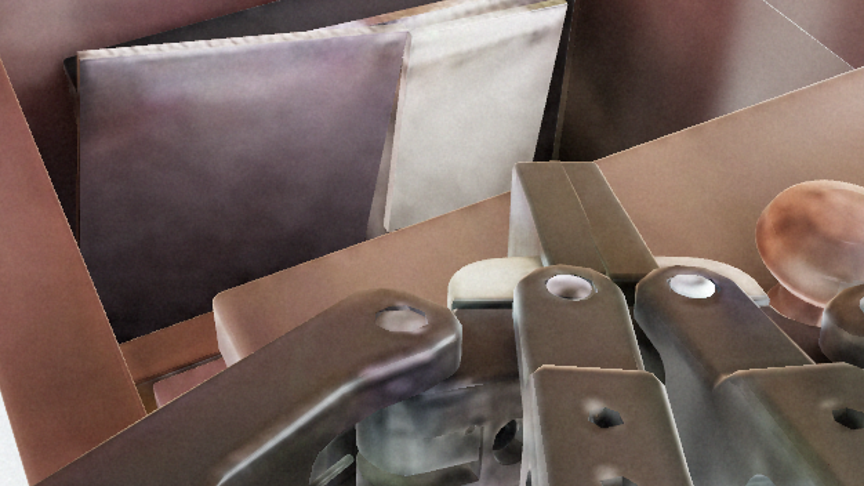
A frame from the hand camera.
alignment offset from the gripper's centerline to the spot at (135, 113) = Left by 5.2 in; down by 5.0 in
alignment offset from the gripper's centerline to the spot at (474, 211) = Left by 0.2 in; down by 0.7 in
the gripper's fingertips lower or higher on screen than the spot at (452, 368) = Higher
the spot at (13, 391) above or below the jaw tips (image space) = Below
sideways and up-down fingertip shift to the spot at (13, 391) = Left by 5.3 in; down by 5.3 in
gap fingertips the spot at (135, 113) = 17.5 in
